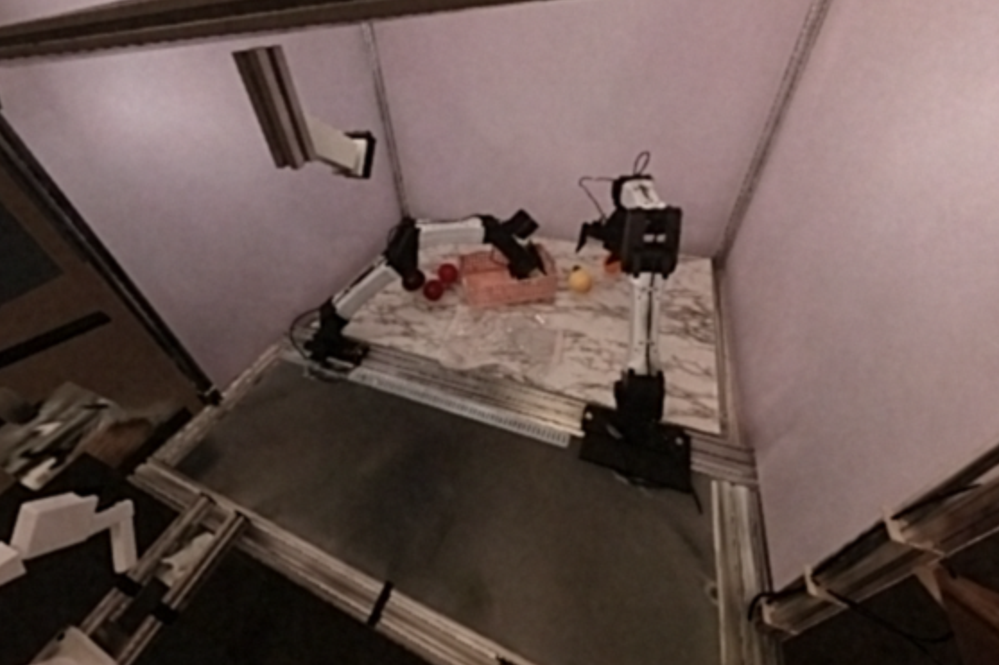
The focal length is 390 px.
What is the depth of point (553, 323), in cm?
111.2
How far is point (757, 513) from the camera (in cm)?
68.4
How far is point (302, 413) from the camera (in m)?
0.969
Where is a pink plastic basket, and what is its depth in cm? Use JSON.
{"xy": [501, 280], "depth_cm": 128.9}
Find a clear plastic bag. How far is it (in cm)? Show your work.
Position in the image: (538, 352)
Endpoints: (446, 333), (561, 348)
Size in pixels = √((561 - 446)² + (348 - 333)²) = 116 px
Actual size ≈ 32.4 cm
Depth = focal length · actual size / size in pixels = 390 · 32.4 / 116 = 108.9 cm
